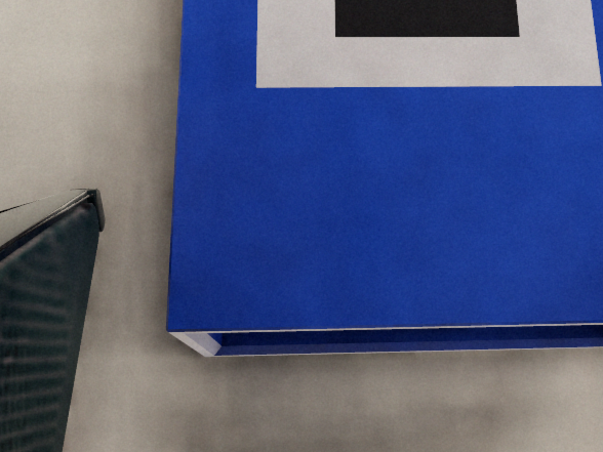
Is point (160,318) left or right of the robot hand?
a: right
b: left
b

